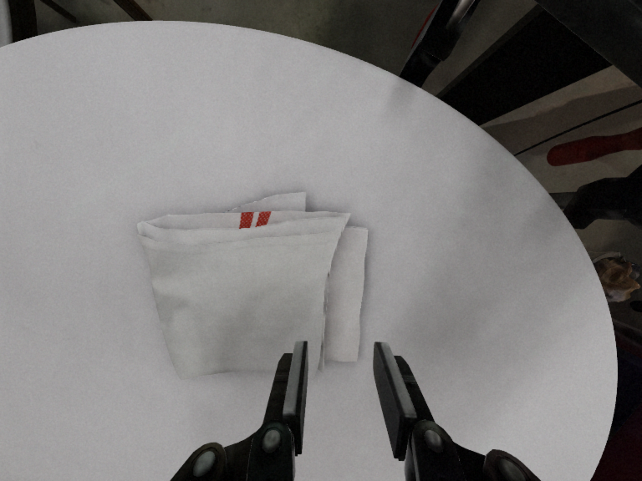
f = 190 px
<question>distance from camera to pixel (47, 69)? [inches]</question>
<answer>~5.6 in</answer>
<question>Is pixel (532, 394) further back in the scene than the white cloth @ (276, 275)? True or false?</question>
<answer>true</answer>
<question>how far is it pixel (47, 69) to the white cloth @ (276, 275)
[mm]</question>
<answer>~228 mm</answer>
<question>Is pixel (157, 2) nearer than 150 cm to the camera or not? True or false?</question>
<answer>true</answer>
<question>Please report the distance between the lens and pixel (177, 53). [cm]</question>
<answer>~14.1 cm</answer>
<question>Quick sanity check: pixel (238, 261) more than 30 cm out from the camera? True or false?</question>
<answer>false</answer>
